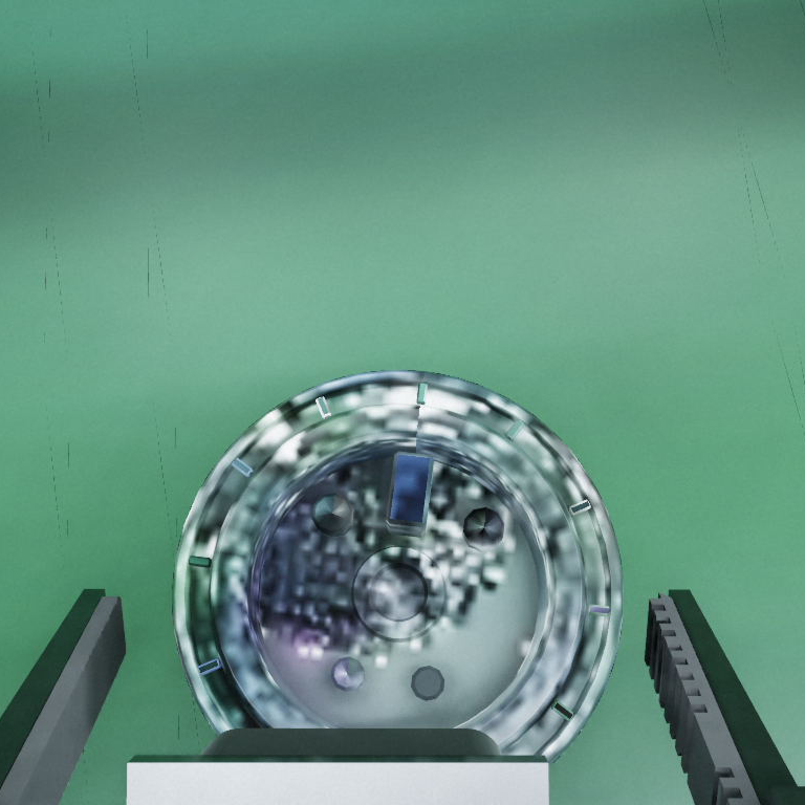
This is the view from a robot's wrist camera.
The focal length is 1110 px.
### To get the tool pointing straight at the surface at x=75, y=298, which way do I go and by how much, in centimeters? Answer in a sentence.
Shift 7.8 cm to the left and 3.3 cm up.

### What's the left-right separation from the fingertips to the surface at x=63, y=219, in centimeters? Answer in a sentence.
That's 8.2 cm to the left.

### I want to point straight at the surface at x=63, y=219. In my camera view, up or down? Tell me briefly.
Up, as the camera sees it.

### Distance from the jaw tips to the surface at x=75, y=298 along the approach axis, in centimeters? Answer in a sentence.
That'd be 9.6 cm.

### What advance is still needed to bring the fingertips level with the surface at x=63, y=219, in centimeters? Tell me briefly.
10.7 cm.

